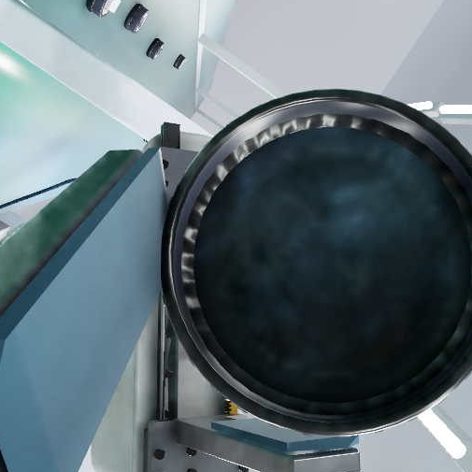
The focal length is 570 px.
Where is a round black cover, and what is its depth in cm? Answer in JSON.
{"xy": [286, 236], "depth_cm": 10.1}
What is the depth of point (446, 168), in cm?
9.7
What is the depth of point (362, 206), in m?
0.101
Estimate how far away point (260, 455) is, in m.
0.145
